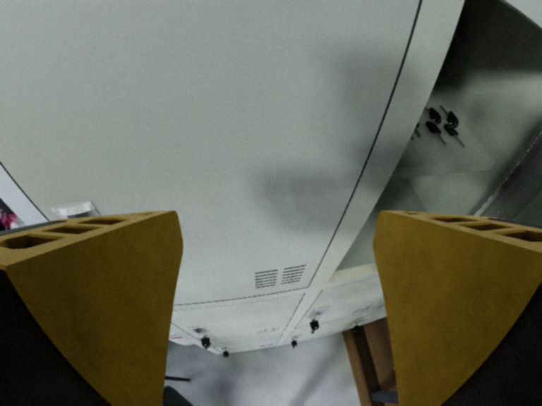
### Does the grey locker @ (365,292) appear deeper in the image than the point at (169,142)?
yep

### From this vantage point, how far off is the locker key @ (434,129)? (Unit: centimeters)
32.8 cm

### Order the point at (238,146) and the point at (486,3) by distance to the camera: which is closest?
the point at (238,146)

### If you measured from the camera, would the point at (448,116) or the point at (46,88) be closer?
the point at (46,88)

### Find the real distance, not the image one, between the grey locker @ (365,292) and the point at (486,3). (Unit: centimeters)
61.7 cm

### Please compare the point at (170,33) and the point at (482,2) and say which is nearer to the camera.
the point at (170,33)

